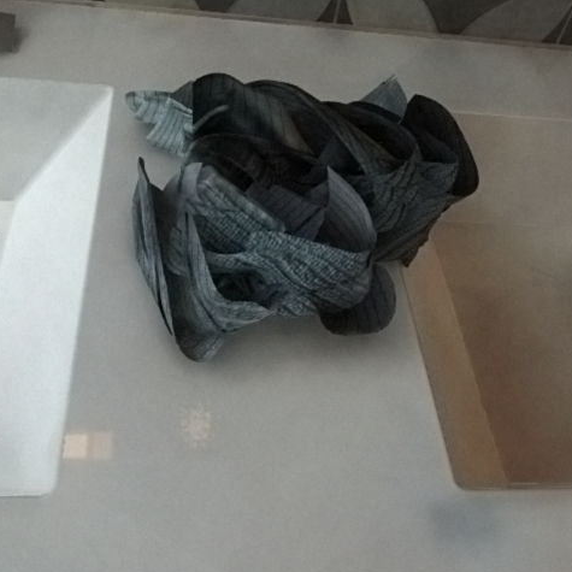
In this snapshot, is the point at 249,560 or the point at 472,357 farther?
the point at 472,357

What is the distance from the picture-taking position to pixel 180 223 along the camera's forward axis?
1.180 ft

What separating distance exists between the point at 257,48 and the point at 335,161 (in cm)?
22.3

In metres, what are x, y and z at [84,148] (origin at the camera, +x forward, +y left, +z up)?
(0.510, 0.152, 0.104)

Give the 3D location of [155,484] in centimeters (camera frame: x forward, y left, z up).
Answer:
(32.4, 6.2, -9.4)

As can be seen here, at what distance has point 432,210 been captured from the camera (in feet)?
1.39

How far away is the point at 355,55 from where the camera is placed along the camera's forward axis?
23.82 inches

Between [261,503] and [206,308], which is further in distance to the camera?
[206,308]

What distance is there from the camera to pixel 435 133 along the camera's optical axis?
1.538ft

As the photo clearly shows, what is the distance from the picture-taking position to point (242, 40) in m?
0.59

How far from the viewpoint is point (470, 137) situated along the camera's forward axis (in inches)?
23.23

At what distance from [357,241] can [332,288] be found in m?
0.05

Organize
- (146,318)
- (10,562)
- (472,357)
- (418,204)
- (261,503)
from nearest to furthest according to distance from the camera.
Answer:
(10,562) < (261,503) < (146,318) < (418,204) < (472,357)

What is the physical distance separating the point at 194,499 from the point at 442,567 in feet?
0.39

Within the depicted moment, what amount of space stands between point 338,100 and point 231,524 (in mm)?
361

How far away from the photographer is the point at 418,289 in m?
0.47

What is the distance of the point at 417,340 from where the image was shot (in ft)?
1.33
